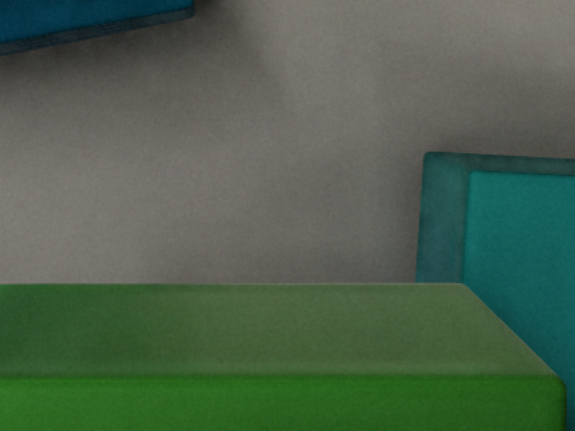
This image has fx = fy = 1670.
### From this vantage point, how far off is the spot at (x=96, y=168) (centimeters)?
30.9

### How far into the scene is the spot at (x=46, y=16), counting from the camera (centimeters)?
25.1

### Please report the distance between the lens and the spot at (x=52, y=217). [centimeters]
31.0

### the depth at the spot at (x=175, y=377) (centimeters)?
13.6

### Between the spot at (x=46, y=0) and the spot at (x=29, y=77), which is further from where the shot was taken?
spot at (x=29, y=77)

### At what distance from the camera does the spot at (x=94, y=380) appear (centimeters)?
13.5

